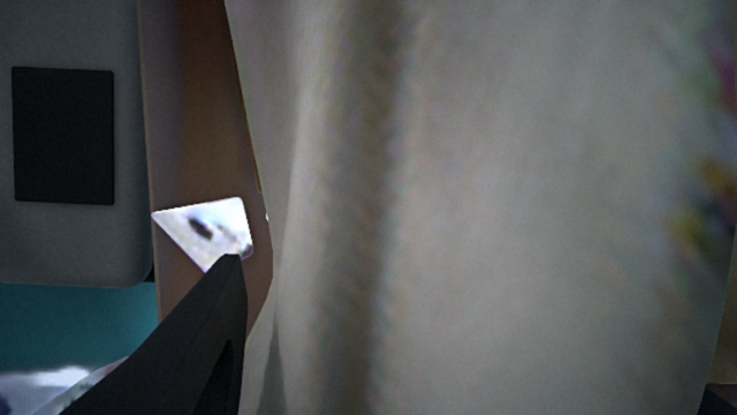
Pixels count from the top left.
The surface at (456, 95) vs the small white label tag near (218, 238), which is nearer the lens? The surface at (456, 95).
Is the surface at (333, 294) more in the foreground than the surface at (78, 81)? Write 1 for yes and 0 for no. 1
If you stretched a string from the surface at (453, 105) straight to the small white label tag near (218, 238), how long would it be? Approx. 0.236 m.
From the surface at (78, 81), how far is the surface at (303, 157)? Approx. 0.966 m.
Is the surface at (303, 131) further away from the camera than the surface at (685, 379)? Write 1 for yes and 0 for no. 1
